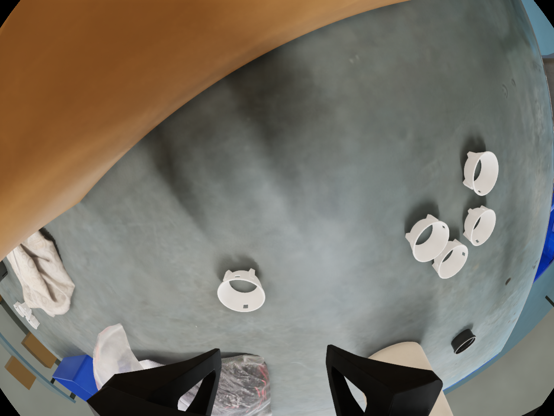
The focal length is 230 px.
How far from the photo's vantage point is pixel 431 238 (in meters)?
0.172

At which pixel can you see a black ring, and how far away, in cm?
(468, 335), 23.8 cm

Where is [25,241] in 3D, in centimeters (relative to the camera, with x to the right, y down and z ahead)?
(-30.6, 4.0, 15.1)

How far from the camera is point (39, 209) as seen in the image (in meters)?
0.055

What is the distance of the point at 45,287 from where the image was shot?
0.601 feet

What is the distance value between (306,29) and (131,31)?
11.7cm

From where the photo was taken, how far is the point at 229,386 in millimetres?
220

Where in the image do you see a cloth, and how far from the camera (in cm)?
(37, 283), 17.1 cm

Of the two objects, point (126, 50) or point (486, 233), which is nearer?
point (126, 50)

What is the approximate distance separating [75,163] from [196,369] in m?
0.094

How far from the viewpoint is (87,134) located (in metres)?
0.044

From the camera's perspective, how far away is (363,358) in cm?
7.9

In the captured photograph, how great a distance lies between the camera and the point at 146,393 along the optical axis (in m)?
0.044

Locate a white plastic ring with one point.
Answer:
(241, 299)

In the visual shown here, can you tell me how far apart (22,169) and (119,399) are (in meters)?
0.065

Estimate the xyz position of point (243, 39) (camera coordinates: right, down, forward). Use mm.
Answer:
(-12, -60, 65)

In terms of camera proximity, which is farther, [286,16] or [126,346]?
[126,346]

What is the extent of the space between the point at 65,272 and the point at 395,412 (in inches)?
13.35

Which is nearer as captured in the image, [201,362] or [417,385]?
[417,385]

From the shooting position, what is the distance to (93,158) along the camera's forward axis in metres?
0.071
